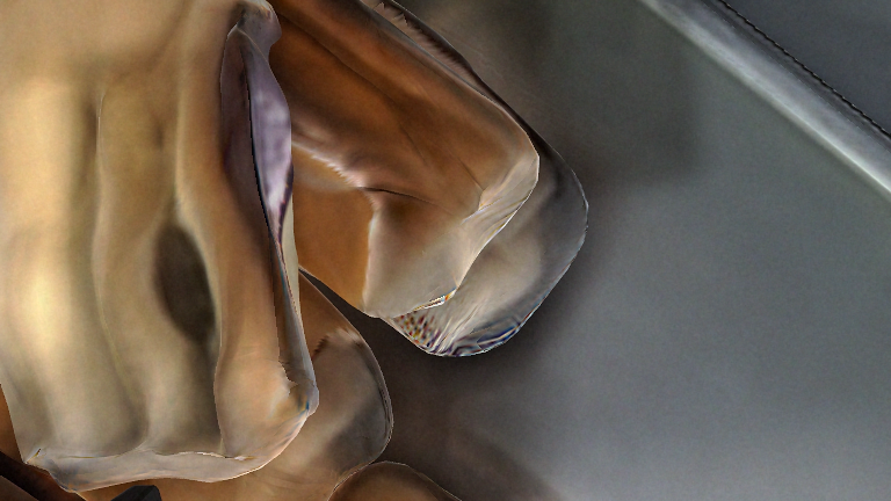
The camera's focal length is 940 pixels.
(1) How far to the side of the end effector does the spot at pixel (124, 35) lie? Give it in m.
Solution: 0.077 meters left
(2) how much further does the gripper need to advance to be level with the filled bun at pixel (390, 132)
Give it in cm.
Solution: about 10.6 centimeters
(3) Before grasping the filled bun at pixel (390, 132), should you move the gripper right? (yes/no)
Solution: no
